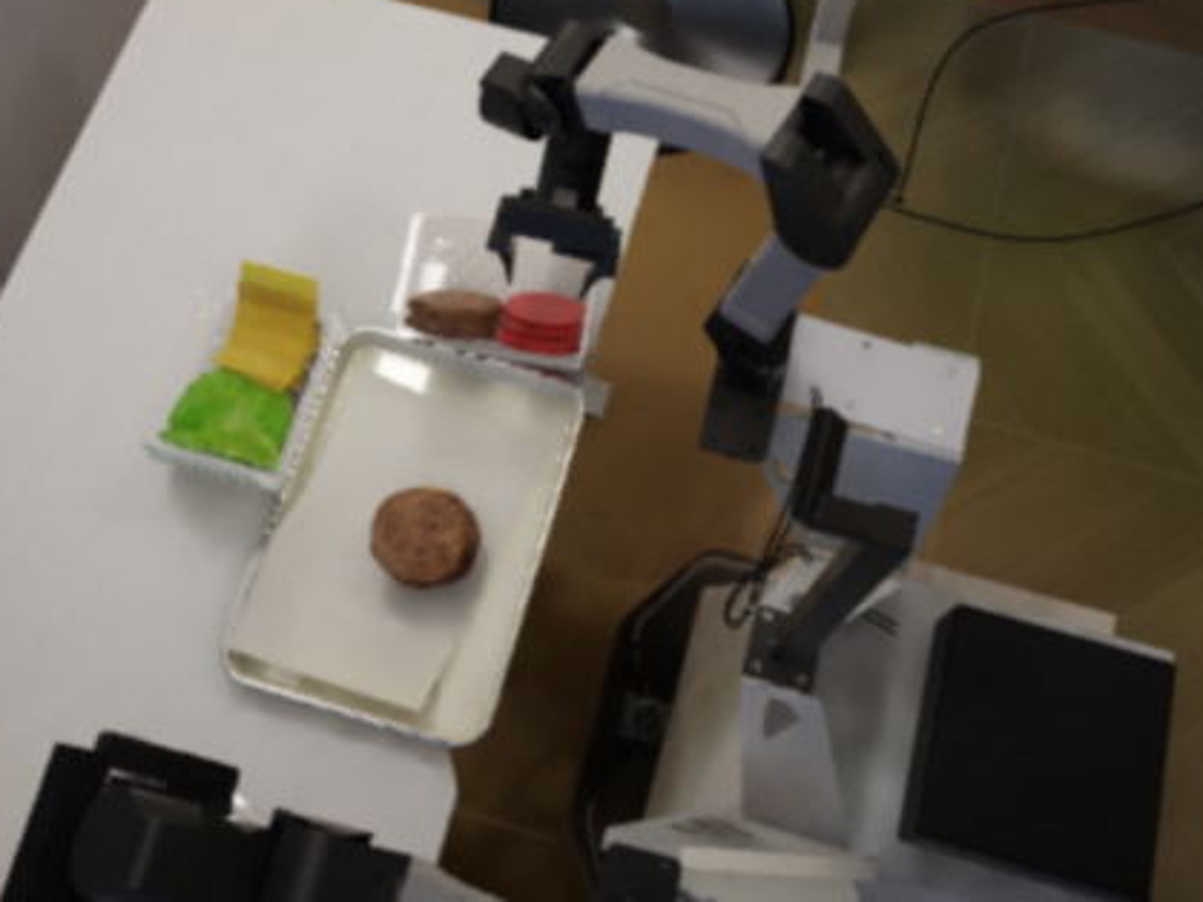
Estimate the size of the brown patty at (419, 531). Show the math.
True span: about 8.9 cm
Edge pixels: (419, 488), (419, 585)
Apparent span = 585 - 488 = 97 px
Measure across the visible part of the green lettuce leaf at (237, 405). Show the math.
True span: about 10.6 cm
Edge pixels: (178, 397), (283, 412)
Apparent span = sqrt((283 - 178)^2 + (412 - 397)^2) = 106 px
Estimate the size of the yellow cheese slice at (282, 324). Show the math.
True span: about 7.7 cm
Edge pixels: (235, 312), (309, 332)
Apparent span = sqrt((309 - 235)^2 + (332 - 312)^2) = 77 px
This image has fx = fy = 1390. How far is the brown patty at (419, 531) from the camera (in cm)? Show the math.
Distance from the camera = focal length * true span / apparent span = 1390 * 8.9 / 97 = 127.5 cm
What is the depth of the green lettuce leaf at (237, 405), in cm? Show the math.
Distance from the camera = focal length * true span / apparent span = 1390 * 10.6 / 106 = 139.0 cm
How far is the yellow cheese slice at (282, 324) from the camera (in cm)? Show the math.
Distance from the camera = focal length * true span / apparent span = 1390 * 7.7 / 77 = 139.0 cm
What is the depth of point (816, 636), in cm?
119.7
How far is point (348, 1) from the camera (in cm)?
157.8
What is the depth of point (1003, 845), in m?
1.36
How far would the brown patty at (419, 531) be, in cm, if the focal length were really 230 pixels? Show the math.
Distance from the camera = focal length * true span / apparent span = 230 * 8.9 / 97 = 21.1 cm
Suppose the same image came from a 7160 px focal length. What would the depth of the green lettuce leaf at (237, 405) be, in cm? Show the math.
Distance from the camera = focal length * true span / apparent span = 7160 * 10.6 / 106 = 716.0 cm
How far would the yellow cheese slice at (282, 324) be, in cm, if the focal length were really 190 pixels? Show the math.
Distance from the camera = focal length * true span / apparent span = 190 * 7.7 / 77 = 19.0 cm
